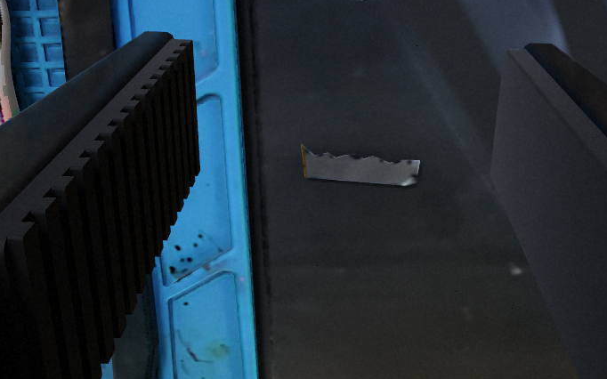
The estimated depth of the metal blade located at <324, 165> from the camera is 25.7 centimeters.
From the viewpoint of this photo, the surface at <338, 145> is 25.6 centimeters away.
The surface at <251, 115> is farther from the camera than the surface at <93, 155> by 18.6 centimeters.
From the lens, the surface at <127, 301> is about 7.9 centimeters away.
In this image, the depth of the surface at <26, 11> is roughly 24.1 centimeters.
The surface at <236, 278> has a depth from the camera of 27.2 centimeters.
